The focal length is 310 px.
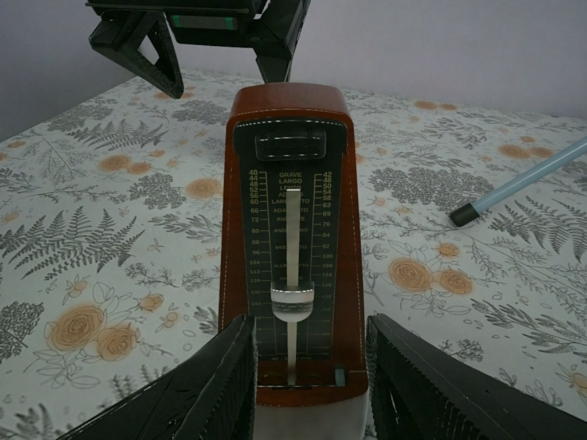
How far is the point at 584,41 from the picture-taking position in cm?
46.5

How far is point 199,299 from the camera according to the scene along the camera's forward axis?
0.271 metres

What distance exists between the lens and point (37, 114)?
0.533 meters

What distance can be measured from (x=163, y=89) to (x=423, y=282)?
28.6 centimetres

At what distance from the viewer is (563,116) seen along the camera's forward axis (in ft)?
1.756

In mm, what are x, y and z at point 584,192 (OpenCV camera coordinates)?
(359, -34, 382)

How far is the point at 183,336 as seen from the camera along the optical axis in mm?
247

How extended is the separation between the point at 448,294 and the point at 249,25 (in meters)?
0.261

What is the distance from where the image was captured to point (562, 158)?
0.281 metres

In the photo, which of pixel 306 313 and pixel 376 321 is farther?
pixel 306 313

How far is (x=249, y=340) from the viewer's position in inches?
2.68

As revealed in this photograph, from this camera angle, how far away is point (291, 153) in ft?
0.297

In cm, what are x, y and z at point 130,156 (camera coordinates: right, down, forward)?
(-23.1, -9.0, 44.0)

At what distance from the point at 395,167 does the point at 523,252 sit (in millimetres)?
177

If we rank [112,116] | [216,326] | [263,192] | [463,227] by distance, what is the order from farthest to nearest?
[112,116], [463,227], [216,326], [263,192]

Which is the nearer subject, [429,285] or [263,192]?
[263,192]

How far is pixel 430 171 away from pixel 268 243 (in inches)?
14.26
